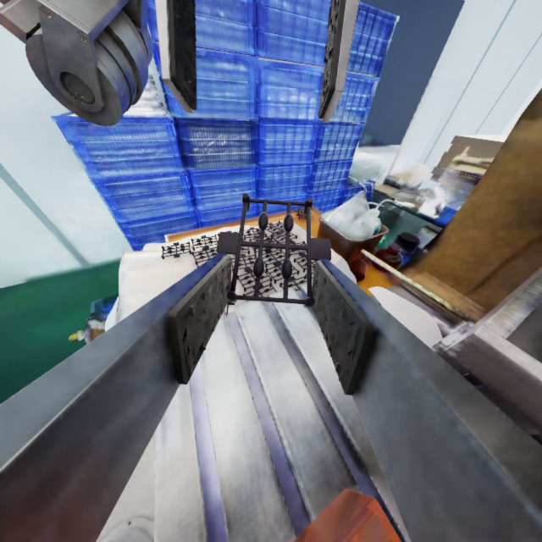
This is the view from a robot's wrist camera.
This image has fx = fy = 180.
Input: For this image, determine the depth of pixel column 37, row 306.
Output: About 1.224m
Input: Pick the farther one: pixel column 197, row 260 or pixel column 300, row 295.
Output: Pixel column 197, row 260
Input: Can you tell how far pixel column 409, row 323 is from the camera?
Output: About 0.227m
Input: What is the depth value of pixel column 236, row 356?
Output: About 0.127m
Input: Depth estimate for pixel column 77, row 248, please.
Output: About 1.387m
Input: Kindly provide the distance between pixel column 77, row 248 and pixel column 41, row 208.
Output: About 0.322m
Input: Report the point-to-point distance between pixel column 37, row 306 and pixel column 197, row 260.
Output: About 1.654m
